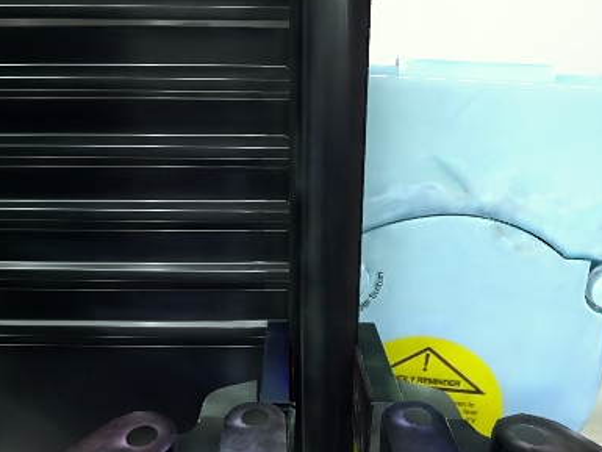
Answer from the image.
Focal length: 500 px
1. camera to point x=465, y=387 distance pls
Answer in meters.
Approximately 0.188 m
2. camera to point x=282, y=446 distance pls
Answer in meters.
Approximately 0.082 m
3. camera to point x=471, y=230 distance pls
Answer in meters.
Approximately 0.172 m
4. camera to point x=85, y=68 distance pls
Answer in meters.
Approximately 0.126 m
5. camera to point x=374, y=233 distance pls
Answer in meters.
Approximately 0.173 m
6. camera to point x=147, y=230 distance pls
Answer in meters.
Approximately 0.136 m
